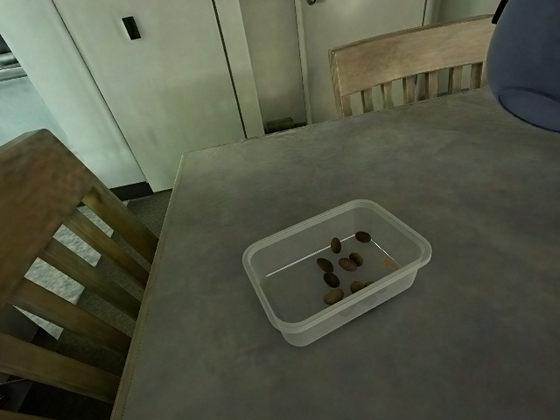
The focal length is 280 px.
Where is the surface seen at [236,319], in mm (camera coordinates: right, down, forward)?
(-41, 105, 266)

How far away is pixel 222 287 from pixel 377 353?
16.2 cm

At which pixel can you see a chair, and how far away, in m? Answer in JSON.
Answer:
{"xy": [30, 180], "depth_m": 0.343}

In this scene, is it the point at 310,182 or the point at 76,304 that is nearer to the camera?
the point at 310,182

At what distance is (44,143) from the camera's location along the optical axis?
379 millimetres

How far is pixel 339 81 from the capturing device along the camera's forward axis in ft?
2.004

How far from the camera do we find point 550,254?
0.883ft

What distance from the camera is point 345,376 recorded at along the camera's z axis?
213 millimetres

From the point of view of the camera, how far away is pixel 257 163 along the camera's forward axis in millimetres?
513

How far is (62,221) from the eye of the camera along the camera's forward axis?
0.362m

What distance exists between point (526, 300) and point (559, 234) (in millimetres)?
105

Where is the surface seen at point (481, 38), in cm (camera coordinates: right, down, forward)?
(47.7, -40.7, 65.7)

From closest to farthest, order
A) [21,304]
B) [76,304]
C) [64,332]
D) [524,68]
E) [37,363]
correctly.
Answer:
[524,68] < [37,363] < [21,304] < [64,332] < [76,304]

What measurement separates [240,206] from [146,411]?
0.260 metres

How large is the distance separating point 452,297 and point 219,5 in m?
1.685

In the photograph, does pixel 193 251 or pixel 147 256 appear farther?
pixel 147 256

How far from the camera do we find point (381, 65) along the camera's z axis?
0.636 m

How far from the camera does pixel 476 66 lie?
693mm
